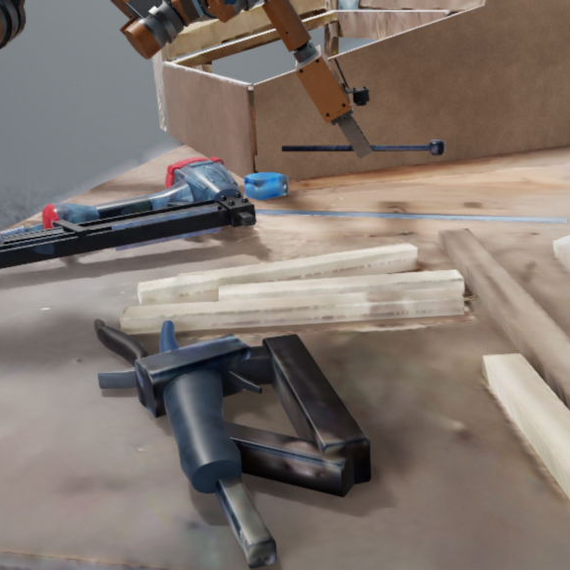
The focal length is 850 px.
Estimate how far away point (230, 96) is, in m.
1.57
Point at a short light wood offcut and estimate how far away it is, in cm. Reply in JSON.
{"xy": [567, 434], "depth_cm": 60.5}
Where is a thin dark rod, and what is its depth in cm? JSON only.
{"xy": [434, 145], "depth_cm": 131.5}
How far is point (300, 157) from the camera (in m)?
1.55
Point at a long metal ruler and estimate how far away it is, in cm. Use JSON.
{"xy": [467, 216], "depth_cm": 125.2}
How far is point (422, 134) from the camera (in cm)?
162.6
